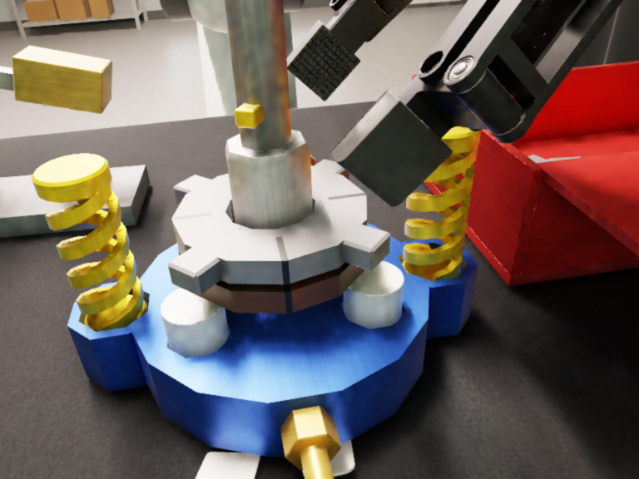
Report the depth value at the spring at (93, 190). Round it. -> 0.14 m.
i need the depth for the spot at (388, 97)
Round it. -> 0.11 m.
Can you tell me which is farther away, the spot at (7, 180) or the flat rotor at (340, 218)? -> The spot at (7, 180).
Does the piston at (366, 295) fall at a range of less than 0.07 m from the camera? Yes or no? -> No.
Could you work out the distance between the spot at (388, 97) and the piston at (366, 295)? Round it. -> 0.06 m.
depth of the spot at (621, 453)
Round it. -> 0.15 m.
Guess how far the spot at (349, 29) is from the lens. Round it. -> 0.17 m.
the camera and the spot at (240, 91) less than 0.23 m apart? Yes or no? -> Yes.
